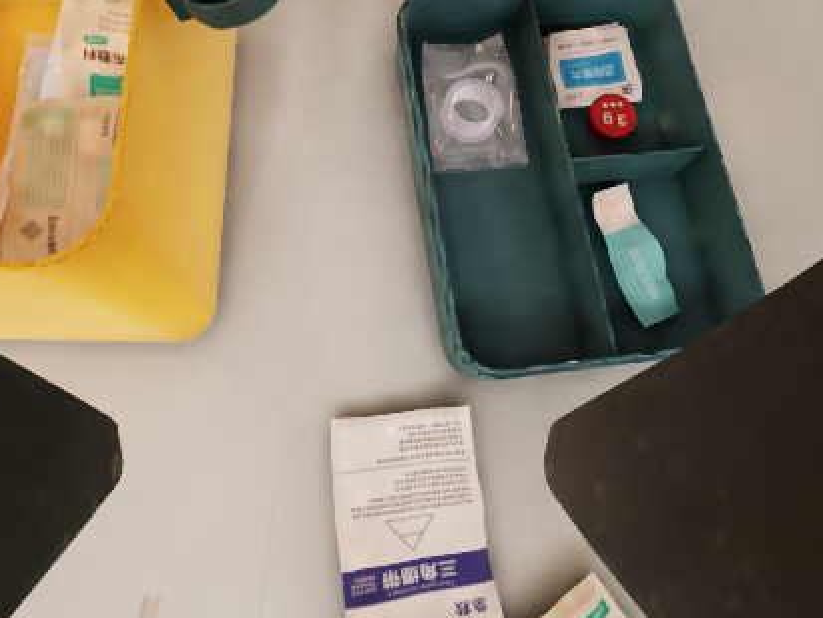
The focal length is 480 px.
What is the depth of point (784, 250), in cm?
26.7
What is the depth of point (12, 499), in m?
0.07
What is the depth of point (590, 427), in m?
0.08
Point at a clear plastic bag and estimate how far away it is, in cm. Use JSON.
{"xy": [495, 130], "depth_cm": 25.9}
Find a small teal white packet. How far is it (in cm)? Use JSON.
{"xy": [642, 254], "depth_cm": 25.1}
